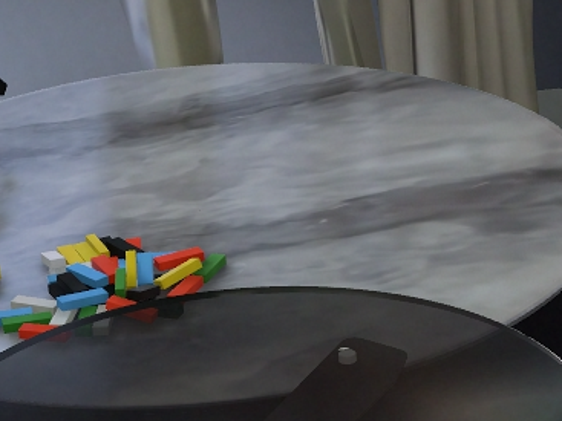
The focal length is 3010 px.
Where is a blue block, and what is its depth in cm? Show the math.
Position in the image: (94, 296)
Endpoints: (56, 305), (108, 294)
Size in the image = √((108 - 56)² + (305 - 294)²) = 53 px
Actual size ≈ 5.5 cm
Depth = focal length × actual size / size in the image = 3010 × 5.5 / 53 = 312.4 cm
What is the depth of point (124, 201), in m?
3.327
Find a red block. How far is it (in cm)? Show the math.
Position in the image: (196, 253)
Endpoints: (154, 264), (203, 253)
Size in the image = √((203 - 154)² + (264 - 253)²) = 50 px
Actual size ≈ 5.4 cm
Depth = focal length × actual size / size in the image = 3010 × 5.4 / 50 = 325.1 cm
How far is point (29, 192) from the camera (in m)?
3.376
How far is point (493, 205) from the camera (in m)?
3.219
